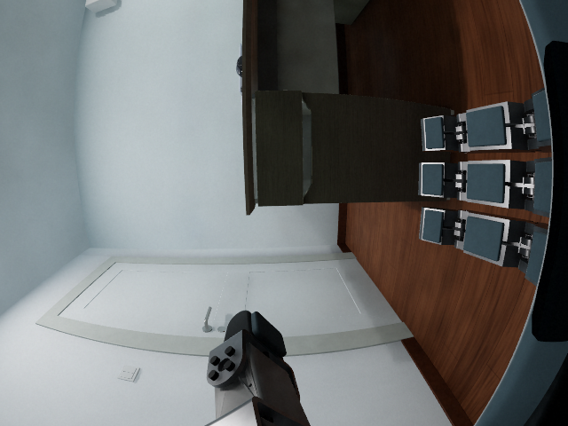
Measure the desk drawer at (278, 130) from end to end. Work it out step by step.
Real size ≈ 33.1 cm
Opposite edges: (278, 90), (279, 205)
Apparent size = √((279 − 278)² + (205 − 90)²) = 115 px
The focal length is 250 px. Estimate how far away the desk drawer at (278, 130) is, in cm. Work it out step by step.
Distance = focal length × real size ÷ apparent size = 250 × 33.1 ÷ 115 = 72.0 cm
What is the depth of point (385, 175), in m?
0.750
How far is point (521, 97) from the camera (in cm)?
41.4
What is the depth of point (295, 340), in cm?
107.4
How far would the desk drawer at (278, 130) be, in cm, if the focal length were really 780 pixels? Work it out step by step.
Distance = focal length × real size ÷ apparent size = 780 × 33.1 ÷ 115 = 224.5 cm
